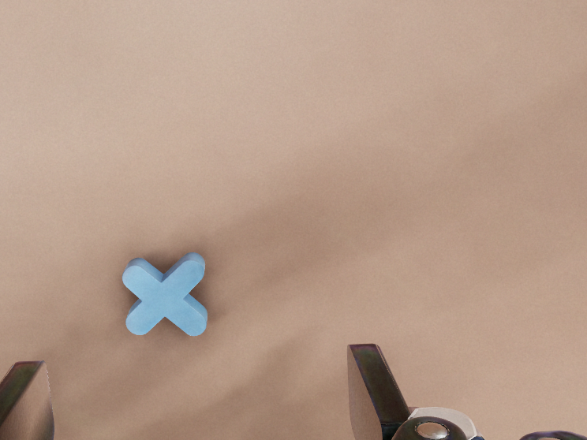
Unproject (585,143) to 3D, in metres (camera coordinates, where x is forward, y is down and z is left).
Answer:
(0.196, -0.023, -0.088)

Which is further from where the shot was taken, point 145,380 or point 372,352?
point 145,380

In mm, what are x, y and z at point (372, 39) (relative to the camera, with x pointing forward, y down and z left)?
(183, -52, -22)

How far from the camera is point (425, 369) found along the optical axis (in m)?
0.21

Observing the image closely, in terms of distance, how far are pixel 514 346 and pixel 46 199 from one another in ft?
0.51

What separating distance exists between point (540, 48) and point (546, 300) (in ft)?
0.26

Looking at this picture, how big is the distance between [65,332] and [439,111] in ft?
0.44

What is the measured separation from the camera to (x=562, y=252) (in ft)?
0.67

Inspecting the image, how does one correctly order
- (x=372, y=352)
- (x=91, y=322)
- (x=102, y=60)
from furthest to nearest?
(x=91, y=322) → (x=102, y=60) → (x=372, y=352)

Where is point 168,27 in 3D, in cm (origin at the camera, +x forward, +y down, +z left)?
(17.6, -5.5, 3.5)

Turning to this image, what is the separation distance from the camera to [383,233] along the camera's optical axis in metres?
0.20

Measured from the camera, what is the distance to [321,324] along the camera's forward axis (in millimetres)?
204

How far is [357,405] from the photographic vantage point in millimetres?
145

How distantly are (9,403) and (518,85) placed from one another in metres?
0.16

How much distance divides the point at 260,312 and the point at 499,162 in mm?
87

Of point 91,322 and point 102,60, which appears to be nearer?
point 102,60

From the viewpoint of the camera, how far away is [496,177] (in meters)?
0.20

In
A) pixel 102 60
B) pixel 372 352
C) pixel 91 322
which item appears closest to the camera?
pixel 372 352

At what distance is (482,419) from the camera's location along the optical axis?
0.22 m

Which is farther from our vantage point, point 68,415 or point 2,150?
point 68,415

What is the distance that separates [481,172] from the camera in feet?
0.64

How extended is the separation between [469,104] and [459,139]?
0.035ft

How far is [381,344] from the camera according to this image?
0.21 m
